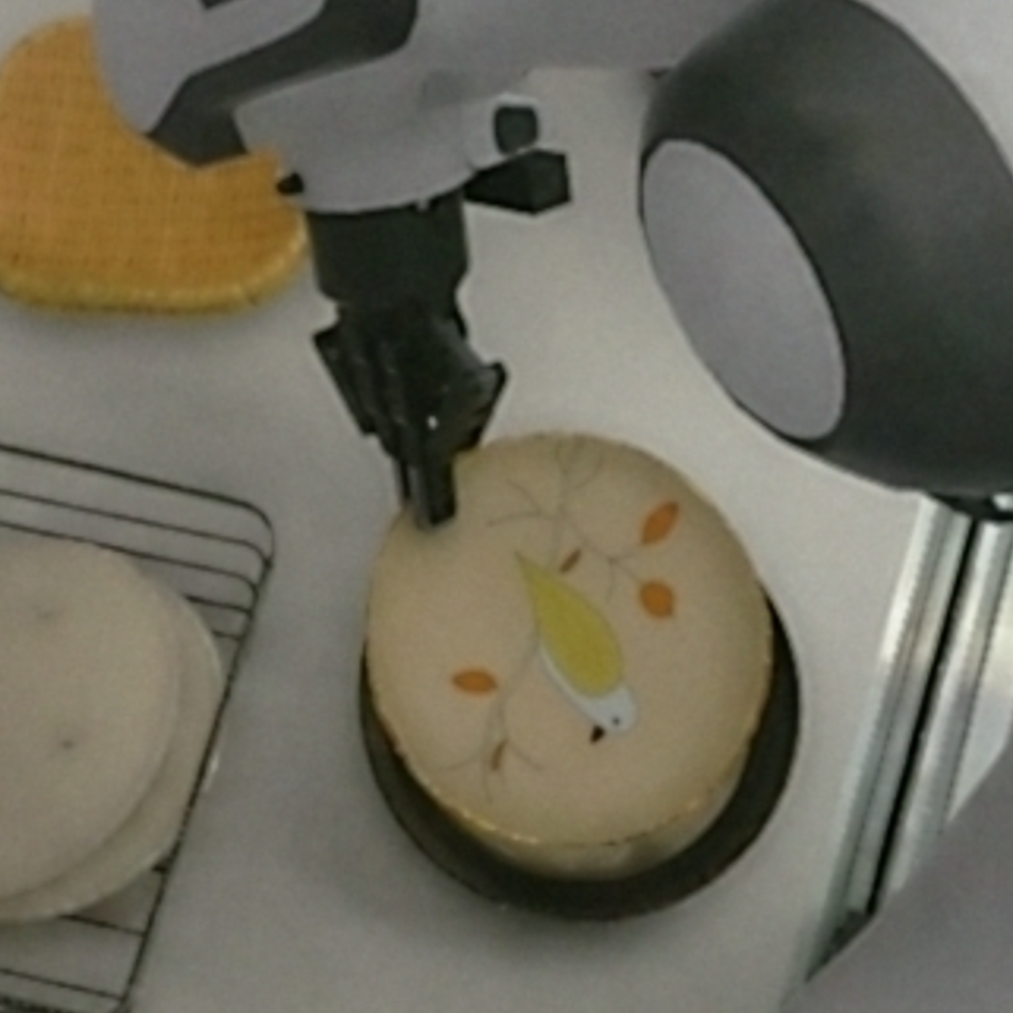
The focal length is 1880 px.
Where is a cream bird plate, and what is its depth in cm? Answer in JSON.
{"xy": [531, 670], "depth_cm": 91.9}
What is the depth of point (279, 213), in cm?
109.4
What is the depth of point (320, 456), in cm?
105.0
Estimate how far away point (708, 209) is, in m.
0.367
